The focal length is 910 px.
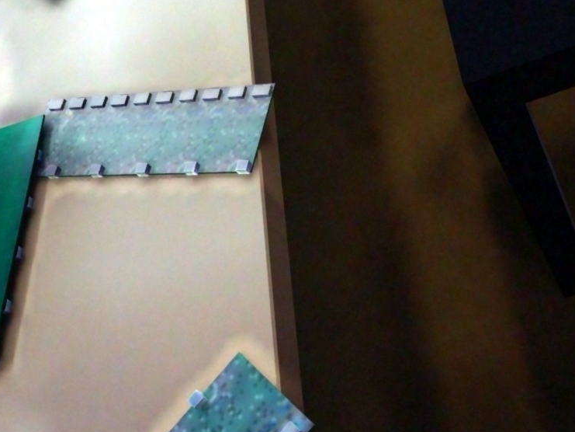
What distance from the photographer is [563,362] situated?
1.031 meters

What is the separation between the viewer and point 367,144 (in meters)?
1.306

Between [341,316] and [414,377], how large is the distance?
137 mm

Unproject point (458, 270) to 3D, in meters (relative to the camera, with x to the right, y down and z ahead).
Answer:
(0.219, 0.070, 1.145)

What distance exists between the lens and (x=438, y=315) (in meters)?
1.128

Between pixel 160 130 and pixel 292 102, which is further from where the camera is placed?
pixel 292 102

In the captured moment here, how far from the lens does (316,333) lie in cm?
119.4

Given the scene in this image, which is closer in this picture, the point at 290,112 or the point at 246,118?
the point at 246,118

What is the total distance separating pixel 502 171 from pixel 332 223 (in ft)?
0.805

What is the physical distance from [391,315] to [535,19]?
524 mm

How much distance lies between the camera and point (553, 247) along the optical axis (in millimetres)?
961

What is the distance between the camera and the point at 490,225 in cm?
115.5

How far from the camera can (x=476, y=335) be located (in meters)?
1.093

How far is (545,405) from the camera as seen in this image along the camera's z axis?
3.334 feet

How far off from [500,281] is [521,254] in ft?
0.143

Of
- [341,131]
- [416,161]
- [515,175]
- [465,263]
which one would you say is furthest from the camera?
[341,131]

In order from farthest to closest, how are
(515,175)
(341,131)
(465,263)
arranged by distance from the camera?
(341,131), (465,263), (515,175)

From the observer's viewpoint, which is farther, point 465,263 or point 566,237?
point 465,263

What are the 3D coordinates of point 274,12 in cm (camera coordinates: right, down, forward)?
(-2.2, -34.2, 152.3)

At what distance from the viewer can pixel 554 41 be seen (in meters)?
0.706

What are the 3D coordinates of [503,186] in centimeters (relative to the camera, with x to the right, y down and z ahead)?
(28.3, -3.8, 117.4)

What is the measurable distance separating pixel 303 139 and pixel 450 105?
0.753ft

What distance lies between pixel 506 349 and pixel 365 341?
7.25 inches
